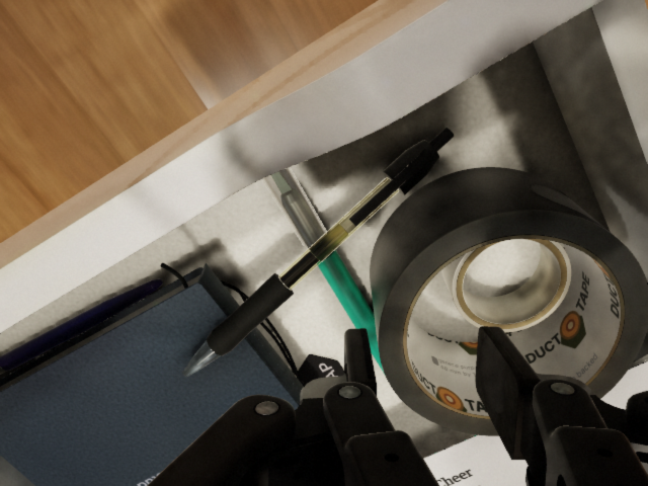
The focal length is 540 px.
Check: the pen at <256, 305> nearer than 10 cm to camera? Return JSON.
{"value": false}

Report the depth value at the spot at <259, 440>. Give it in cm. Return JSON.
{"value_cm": 10.5}

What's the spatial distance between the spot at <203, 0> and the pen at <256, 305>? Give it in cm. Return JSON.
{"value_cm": 55.2}

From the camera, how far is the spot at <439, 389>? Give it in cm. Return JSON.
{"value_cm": 21.7}

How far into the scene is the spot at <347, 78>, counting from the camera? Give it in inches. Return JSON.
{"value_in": 4.6}

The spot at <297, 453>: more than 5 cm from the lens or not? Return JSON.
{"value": true}

